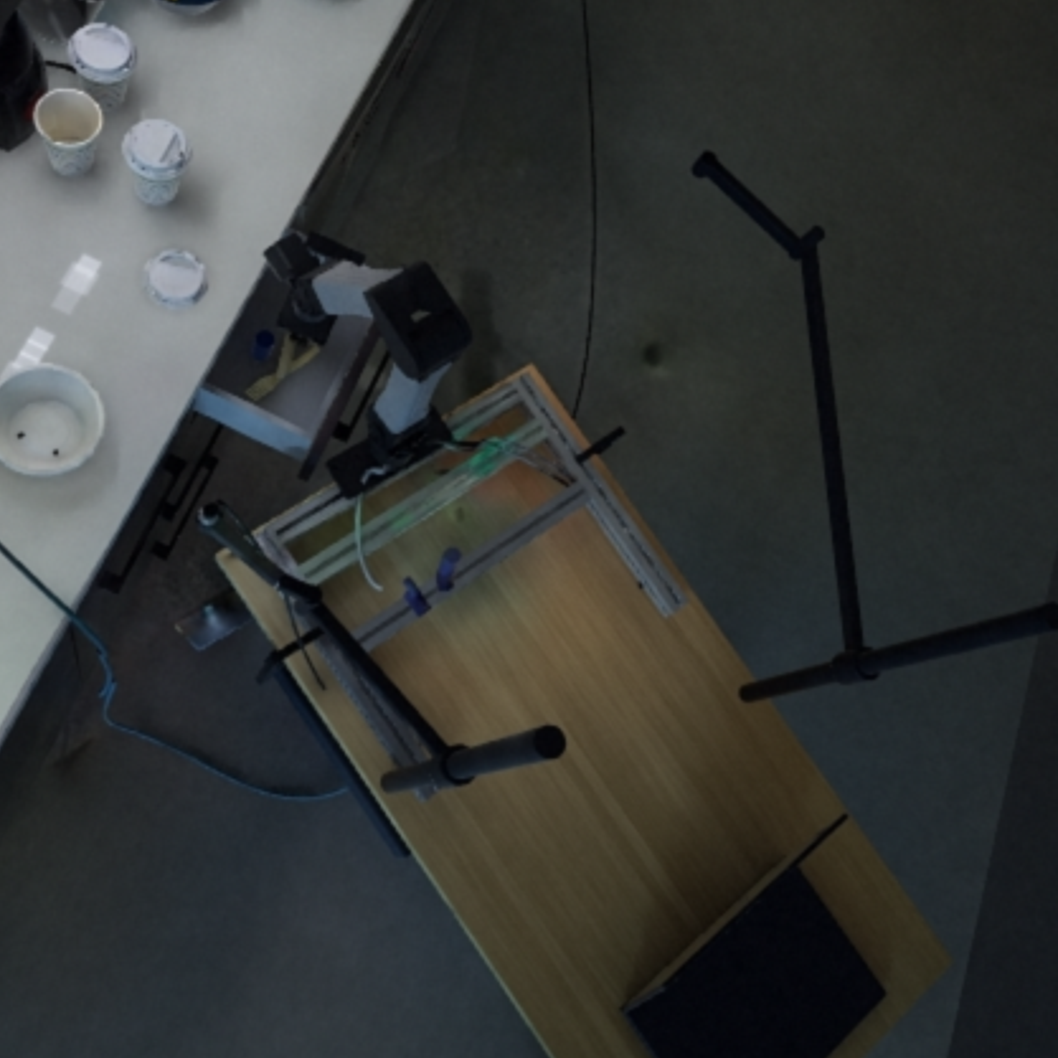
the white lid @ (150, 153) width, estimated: 8 cm
